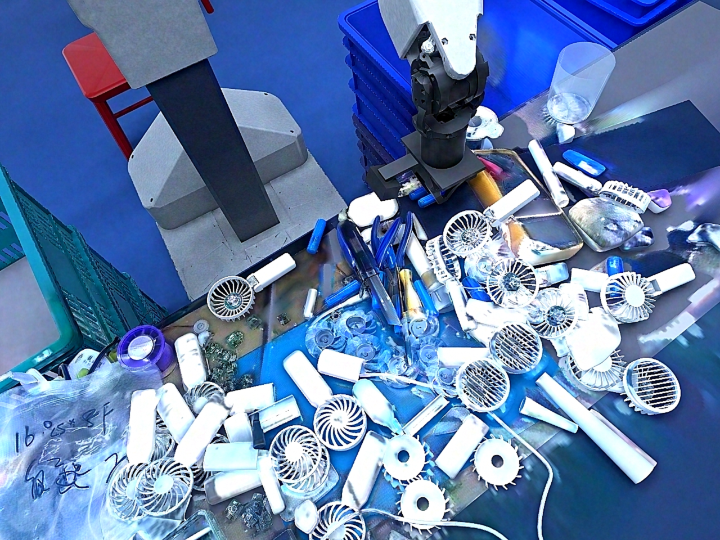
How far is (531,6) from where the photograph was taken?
1124mm

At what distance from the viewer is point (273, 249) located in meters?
1.304

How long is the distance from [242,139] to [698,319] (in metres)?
0.901

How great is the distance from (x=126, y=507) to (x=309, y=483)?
0.210m

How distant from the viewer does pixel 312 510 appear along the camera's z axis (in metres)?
0.522

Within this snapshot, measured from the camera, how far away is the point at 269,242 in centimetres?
131.5

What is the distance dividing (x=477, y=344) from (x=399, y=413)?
0.132 metres

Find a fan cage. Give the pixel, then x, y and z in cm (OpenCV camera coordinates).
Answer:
(648,392), at (33.3, 14.1, 54.9)

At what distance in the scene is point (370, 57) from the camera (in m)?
1.069

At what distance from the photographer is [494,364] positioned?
1.837 ft

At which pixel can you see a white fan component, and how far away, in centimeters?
[224,488], 53.6 centimeters

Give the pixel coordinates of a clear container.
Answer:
(594, 67)

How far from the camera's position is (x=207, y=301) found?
2.114 feet

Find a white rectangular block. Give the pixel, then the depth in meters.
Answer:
(467, 439), 0.543 meters

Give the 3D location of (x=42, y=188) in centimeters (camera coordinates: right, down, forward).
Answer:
(-121.9, -31.2, 182.7)

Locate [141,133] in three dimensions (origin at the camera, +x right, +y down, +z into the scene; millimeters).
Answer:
(-880, -551, 1917)

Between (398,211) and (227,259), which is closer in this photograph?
(398,211)

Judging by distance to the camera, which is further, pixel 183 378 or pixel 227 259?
pixel 227 259

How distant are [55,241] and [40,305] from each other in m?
0.156

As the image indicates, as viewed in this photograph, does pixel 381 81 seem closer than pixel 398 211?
No

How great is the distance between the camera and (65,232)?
1.073 metres
